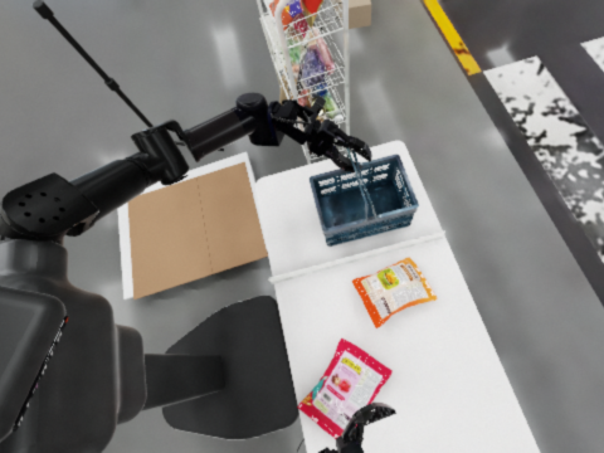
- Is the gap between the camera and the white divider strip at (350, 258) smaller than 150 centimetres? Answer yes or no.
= yes
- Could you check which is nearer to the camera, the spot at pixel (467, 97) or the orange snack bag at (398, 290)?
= orange snack bag at (398, 290)
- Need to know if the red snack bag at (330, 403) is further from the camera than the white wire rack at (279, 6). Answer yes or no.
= no
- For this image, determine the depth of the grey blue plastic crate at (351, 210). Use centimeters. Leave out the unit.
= 111.5
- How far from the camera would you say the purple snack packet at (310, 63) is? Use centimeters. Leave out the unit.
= 147.0
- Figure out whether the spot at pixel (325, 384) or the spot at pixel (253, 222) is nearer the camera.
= spot at pixel (325, 384)
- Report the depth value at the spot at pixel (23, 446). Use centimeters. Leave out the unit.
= 37.2
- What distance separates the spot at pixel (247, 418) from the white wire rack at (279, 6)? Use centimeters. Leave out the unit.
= 159.4
